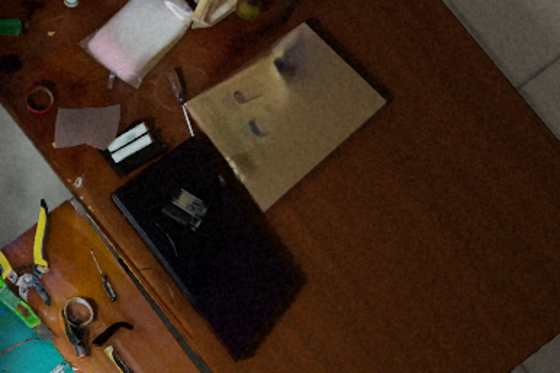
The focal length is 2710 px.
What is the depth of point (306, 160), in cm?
418.3
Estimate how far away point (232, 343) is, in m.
4.10
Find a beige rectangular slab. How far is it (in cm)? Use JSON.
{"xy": [301, 126], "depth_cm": 419.6}
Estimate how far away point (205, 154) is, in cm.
417.1
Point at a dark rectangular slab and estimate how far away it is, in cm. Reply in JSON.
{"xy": [205, 269], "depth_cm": 412.5}
